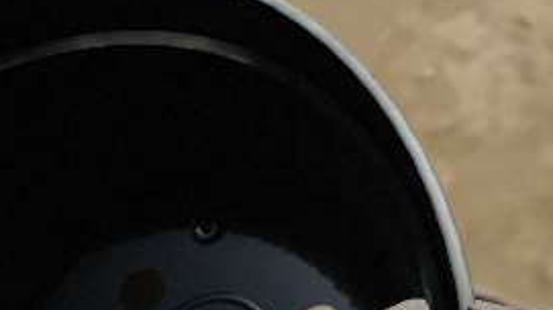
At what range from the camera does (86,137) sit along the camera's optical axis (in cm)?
14.5

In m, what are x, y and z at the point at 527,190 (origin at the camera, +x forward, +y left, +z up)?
(0.278, -0.161, -0.023)

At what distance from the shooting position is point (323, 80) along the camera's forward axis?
0.095 metres

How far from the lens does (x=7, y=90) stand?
0.127 m

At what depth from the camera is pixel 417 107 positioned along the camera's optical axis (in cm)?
32.7

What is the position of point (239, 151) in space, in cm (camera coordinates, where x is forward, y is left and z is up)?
(15.1, 0.8, 0.1)

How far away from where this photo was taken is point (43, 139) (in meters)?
0.141

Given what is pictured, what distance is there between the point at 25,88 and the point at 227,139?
0.152 ft

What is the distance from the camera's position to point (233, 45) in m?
0.106

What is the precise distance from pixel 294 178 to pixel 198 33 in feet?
0.191

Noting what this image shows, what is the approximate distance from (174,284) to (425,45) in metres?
0.260

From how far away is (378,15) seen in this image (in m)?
0.368

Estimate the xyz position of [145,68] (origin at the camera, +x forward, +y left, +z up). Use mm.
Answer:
(122, 27, 20)

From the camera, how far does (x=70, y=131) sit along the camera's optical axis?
14.2 cm

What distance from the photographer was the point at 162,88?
0.422ft
